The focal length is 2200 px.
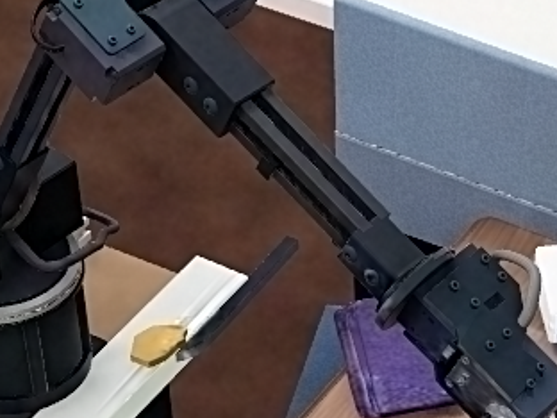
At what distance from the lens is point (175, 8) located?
3.507ft

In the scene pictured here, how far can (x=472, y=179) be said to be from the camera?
4.839ft

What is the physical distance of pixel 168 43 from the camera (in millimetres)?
1062

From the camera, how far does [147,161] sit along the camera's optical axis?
2.615m

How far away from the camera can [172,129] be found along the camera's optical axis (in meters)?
2.659

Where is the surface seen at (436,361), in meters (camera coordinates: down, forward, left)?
(0.072, 1.036, -0.074)

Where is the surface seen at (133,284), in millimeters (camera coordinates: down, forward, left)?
(49, 1446, 94)

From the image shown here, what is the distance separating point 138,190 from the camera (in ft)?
8.451

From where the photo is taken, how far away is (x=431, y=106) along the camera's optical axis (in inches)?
57.37

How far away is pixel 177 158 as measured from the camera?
261.8cm

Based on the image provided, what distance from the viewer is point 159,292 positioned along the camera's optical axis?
4.724 feet
